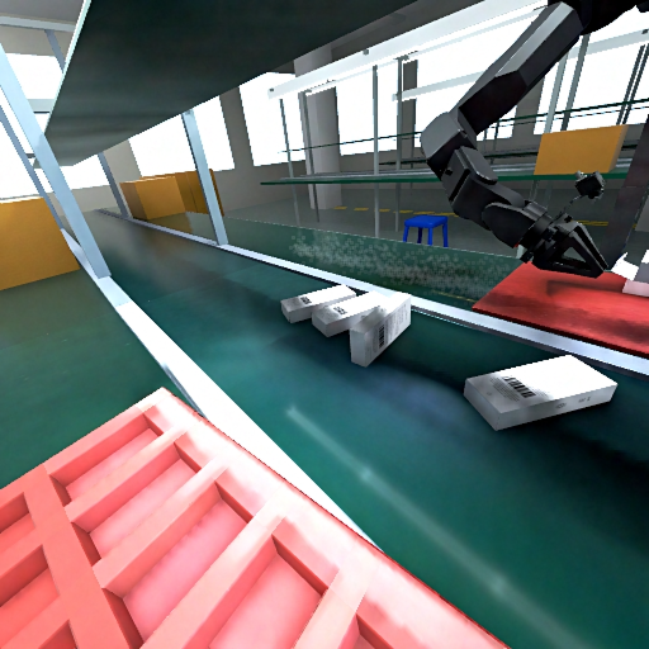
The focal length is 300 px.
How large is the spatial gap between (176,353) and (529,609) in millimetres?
550

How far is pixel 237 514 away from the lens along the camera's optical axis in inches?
10.59

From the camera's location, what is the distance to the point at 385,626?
0.588ft

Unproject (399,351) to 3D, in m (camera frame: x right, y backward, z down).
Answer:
(0.126, -0.503, 0.046)

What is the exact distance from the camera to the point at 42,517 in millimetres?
266

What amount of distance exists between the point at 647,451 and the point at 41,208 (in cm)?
160.4

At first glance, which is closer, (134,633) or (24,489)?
(134,633)

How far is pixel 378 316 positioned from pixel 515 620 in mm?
358

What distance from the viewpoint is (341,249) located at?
1.06 meters

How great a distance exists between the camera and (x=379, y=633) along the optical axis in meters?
0.18

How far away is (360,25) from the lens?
0.46 metres

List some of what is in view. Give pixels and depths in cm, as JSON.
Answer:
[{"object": "metal rail", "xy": [458, 314], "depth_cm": 56.7}, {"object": "closed white box", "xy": [392, 322], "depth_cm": 51.0}]

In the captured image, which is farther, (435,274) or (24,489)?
(435,274)

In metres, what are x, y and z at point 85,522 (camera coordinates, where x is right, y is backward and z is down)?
(-0.213, -0.268, 0.177)

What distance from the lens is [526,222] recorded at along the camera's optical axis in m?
0.48

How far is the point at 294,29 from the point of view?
44.6cm

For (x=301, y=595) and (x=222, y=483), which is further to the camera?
(x=222, y=483)

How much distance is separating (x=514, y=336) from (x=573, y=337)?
0.09m
